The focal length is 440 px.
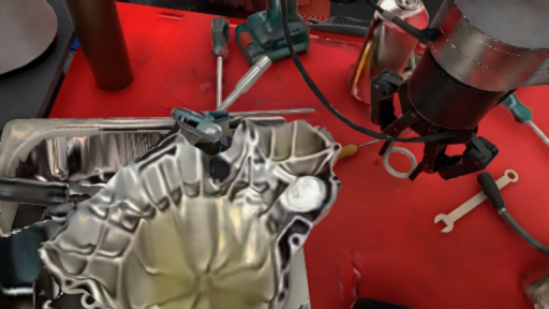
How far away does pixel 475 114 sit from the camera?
37.4cm

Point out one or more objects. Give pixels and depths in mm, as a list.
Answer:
- silver engine side cover (153, 229): 435 mm
- off-white ring (394, 150): 526 mm
- brown aerosol (100, 55): 545 mm
- combination wrench (461, 211): 566 mm
- green handled screwdriver (522, 111): 620 mm
- curved grey tube (484, 182): 571 mm

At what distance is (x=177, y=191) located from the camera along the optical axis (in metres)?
0.454

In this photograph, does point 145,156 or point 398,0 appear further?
point 398,0

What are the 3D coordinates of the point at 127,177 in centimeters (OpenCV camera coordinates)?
(-15.0, 2.3, 45.1)

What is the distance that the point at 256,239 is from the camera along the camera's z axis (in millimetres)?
444

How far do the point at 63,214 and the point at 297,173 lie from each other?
24.5 centimetres

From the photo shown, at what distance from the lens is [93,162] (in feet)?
1.707

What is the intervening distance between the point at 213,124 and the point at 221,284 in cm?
16.4

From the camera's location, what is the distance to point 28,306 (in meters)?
0.432

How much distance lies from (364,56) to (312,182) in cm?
23.4

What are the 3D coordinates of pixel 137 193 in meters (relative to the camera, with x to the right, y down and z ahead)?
(-0.138, 0.040, 0.449)

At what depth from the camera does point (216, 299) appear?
423 millimetres

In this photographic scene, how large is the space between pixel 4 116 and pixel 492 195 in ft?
1.963

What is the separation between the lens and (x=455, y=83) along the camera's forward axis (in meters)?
0.349

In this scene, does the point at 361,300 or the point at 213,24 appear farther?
the point at 213,24

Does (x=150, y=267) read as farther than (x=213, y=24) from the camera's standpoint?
No

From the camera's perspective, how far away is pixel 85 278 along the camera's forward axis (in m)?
0.385
